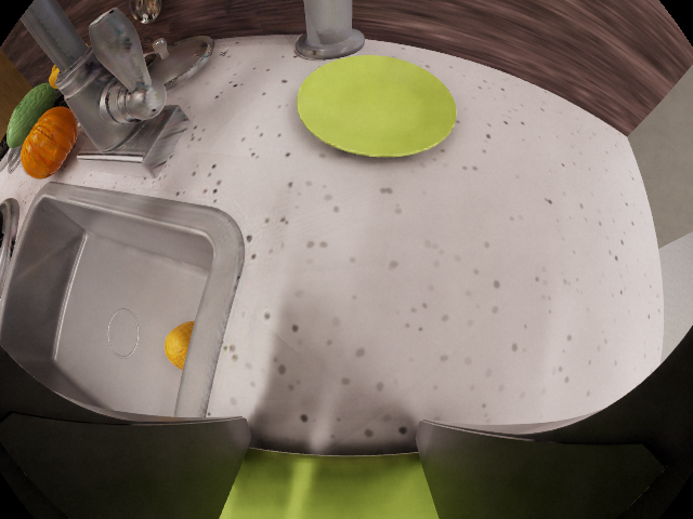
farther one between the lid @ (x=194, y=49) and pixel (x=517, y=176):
the lid @ (x=194, y=49)
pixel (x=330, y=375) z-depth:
4.0 inches
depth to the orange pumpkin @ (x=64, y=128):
4.7 inches
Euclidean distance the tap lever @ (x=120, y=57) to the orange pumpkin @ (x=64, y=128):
5.2 inches
